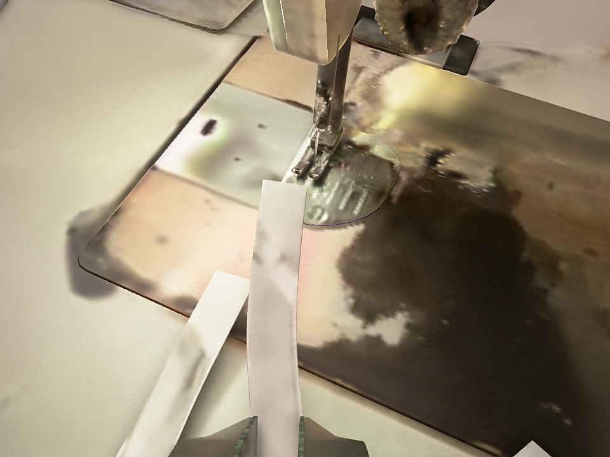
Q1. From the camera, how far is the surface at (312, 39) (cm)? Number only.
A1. 15.6

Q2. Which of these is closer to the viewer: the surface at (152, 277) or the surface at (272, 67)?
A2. surface at (152, 277)

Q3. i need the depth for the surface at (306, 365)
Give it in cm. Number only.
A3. 17.5

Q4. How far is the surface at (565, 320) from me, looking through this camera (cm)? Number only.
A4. 18.9

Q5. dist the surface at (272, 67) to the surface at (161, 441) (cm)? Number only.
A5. 18.7

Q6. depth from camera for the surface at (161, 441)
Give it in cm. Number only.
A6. 15.2

